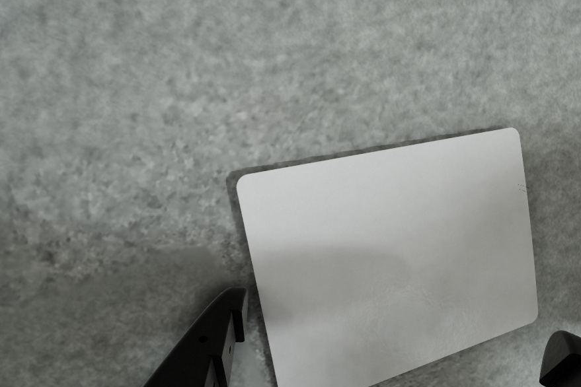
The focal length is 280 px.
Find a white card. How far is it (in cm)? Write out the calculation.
Pixel: (418, 266)
Edge pixels: (375, 151), (420, 366)
Size in the image = √((420 − 375)² + (366 − 151)²) = 220 px
Actual size ≈ 6.2 cm
Depth = focal length × actual size / size in the image = 280 × 6.2 / 220 = 7.9 cm
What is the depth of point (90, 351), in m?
0.061
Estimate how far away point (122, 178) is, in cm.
6.2
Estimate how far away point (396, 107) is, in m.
0.077
